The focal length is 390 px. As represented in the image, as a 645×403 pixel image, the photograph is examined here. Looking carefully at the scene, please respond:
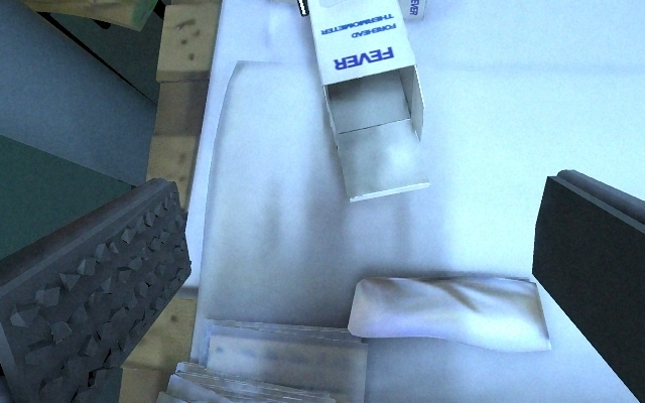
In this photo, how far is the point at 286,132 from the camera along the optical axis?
367 millimetres

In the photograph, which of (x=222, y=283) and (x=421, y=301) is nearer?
(x=421, y=301)

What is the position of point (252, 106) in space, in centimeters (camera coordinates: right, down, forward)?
(-6.7, -9.1, 37.2)

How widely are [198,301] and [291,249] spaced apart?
0.096 m

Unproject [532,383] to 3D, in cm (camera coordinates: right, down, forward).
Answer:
(16.2, 14.0, 30.0)

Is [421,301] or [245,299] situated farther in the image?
[245,299]

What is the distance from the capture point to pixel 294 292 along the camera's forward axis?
339 mm

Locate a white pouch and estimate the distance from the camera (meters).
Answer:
[378,309], 0.300 meters

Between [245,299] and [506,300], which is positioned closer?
[506,300]

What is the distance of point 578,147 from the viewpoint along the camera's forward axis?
32.9 centimetres

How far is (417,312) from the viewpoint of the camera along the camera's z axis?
0.298m

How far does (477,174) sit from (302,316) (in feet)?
0.637

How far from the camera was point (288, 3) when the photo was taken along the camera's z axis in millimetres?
400

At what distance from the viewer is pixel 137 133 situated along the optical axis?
2.310 feet

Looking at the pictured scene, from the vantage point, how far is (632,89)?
0.334 meters

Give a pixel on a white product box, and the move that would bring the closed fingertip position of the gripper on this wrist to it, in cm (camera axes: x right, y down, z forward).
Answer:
(385,159), offset (2.7, -2.9, 12.0)

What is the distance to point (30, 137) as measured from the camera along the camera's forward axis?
1.856ft

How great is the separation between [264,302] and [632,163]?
0.329m

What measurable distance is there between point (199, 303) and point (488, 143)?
292 millimetres
